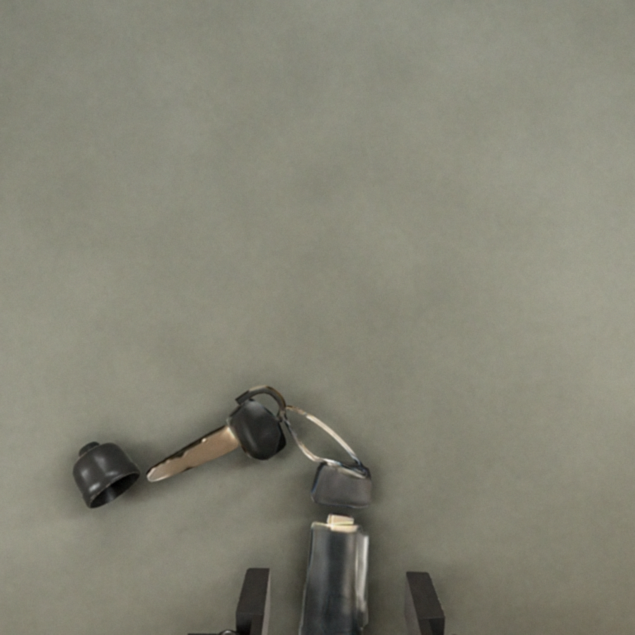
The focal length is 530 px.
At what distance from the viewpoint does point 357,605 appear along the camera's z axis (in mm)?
165

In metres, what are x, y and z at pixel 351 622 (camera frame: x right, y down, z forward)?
(0.011, 0.093, 0.162)

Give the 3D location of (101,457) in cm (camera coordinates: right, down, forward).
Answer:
(-7.1, 4.6, 17.4)

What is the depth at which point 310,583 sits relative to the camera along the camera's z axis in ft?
0.55

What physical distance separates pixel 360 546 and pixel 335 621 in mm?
22

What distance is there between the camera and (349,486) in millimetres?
177

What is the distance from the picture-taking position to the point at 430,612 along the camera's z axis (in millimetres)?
150

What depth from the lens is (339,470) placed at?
17.5cm

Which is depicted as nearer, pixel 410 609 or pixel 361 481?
pixel 410 609

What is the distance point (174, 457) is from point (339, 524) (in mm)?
58

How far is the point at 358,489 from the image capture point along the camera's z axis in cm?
17.9

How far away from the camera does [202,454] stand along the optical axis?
0.566 feet

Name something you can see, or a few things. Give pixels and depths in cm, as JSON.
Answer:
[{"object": "black cap", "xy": [104, 472], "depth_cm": 17.2}]

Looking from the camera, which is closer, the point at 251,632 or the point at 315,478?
the point at 251,632

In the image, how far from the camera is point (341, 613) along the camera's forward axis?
16.1cm

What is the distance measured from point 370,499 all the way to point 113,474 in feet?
0.28

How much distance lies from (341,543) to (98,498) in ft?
0.28
